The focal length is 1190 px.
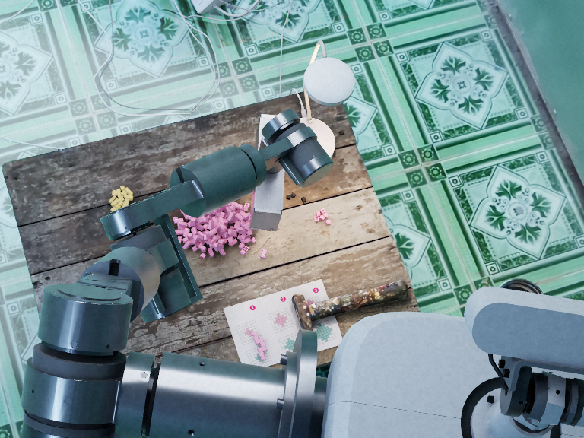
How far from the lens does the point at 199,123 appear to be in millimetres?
2129

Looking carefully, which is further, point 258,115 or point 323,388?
point 258,115

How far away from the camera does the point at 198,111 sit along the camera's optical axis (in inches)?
96.95

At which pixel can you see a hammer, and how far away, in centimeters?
(353,299), 201.3 centimeters

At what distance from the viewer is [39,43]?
2481 mm

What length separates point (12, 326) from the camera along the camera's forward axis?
7.405 feet

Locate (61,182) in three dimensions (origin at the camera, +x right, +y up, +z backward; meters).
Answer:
(-0.398, 0.062, -2.060)

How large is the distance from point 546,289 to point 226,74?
794mm

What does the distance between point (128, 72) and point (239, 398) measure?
1482 mm

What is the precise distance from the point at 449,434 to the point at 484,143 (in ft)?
4.98

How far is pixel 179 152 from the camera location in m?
2.10

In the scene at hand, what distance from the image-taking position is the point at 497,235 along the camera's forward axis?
2.43 m

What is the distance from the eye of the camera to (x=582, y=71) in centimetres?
236.5

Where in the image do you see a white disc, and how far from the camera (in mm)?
[338, 87], 1802 mm

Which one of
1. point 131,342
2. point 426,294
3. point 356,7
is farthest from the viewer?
point 356,7

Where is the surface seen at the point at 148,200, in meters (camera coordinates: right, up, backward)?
(-0.182, 0.024, -1.512)

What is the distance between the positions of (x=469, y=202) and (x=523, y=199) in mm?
115

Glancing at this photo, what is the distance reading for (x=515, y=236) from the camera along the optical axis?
2434 millimetres
